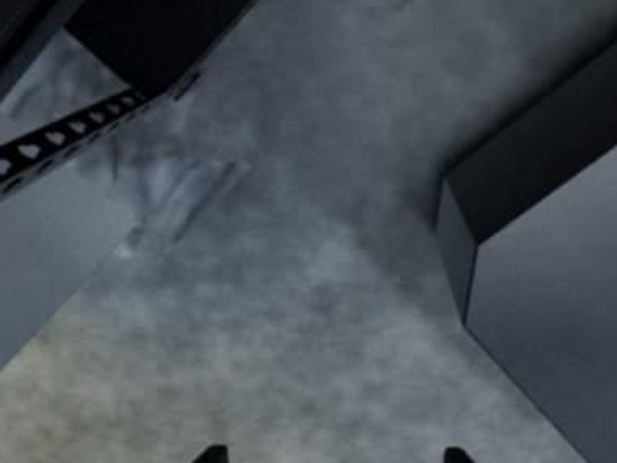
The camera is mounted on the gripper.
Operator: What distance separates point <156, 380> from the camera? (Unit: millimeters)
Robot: About 911 millimetres
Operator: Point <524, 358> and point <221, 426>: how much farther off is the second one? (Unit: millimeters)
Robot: About 381 millimetres
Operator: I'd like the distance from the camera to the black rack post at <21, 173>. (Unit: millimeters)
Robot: About 362 millimetres
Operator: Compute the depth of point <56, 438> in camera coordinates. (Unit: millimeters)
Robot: About 970 millimetres
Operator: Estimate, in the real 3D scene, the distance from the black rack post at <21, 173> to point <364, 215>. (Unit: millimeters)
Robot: About 483 millimetres
